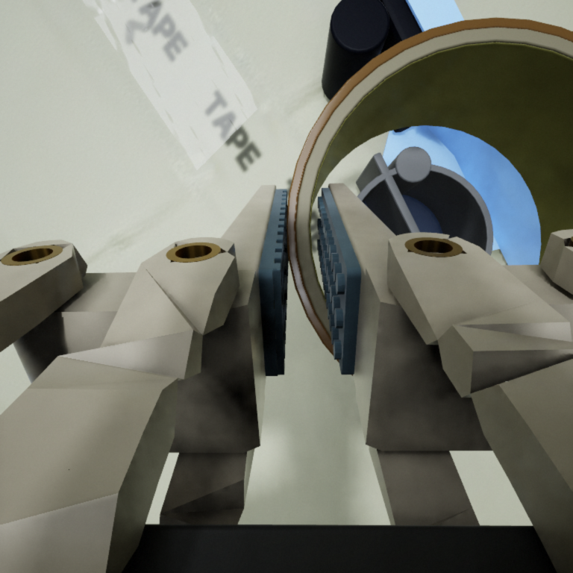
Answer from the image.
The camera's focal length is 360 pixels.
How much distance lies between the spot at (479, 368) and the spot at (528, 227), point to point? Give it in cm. 19.0
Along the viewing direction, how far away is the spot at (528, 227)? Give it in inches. 7.0
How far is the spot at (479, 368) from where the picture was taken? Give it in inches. 0.9
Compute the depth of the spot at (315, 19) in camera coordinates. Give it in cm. 20.9
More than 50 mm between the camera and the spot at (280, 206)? yep
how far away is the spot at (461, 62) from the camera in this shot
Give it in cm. 9.3
